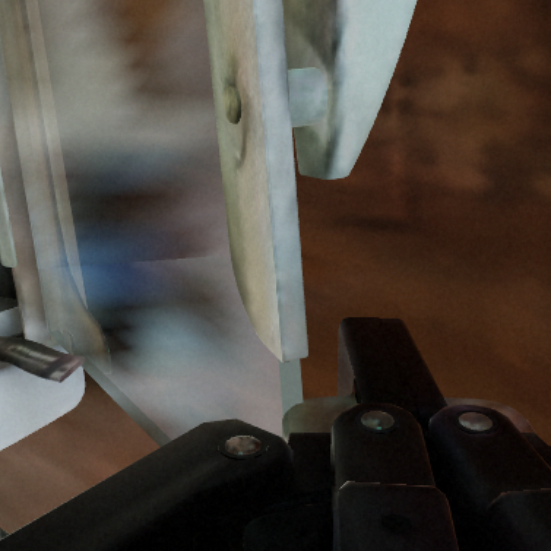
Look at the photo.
Prompt: Give the depth of point (257, 249) relative to the camera. Use centimetres. Leave out the unit.
Response: 13.8

Prompt: Could you estimate how far point (325, 208) is from the camera? Use centimetres. Leave out the unit.
Response: 26.0

Prompt: Depth reading at point (174, 528)? Use centimetres. Leave out the unit.
Response: 10.5

Prompt: What's the as-the-crow-flies distance from point (325, 208) to point (5, 502)? Use centimetres. Leave out the unit.
Response: 23.1

Prompt: What distance is point (62, 367) from the camera at? Use centimetres. Leave out the unit.
Response: 26.1

Prompt: Point (257, 249) and point (447, 206): distance? Use centimetres. Leave out the unit.
Response: 10.8

Prompt: How far is point (447, 206) from me, looking through this camera? Use centimetres. Leave out the unit.
Response: 23.6

Prompt: Estimate depth: point (5, 502). Use centimetres. Leave out the unit.
Response: 41.3

